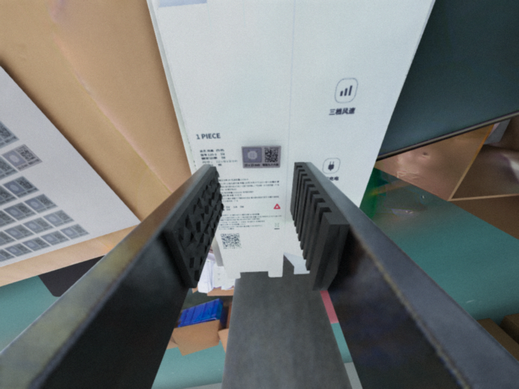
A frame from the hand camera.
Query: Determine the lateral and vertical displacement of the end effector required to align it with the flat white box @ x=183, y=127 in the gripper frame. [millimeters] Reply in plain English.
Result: About 51 millimetres left and 18 millimetres up.
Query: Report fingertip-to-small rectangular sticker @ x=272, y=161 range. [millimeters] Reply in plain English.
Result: The gap is 40 millimetres.
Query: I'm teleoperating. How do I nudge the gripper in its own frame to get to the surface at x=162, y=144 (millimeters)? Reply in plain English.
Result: 76 millimetres left, 4 millimetres up and 65 millimetres forward, relative to the hand.
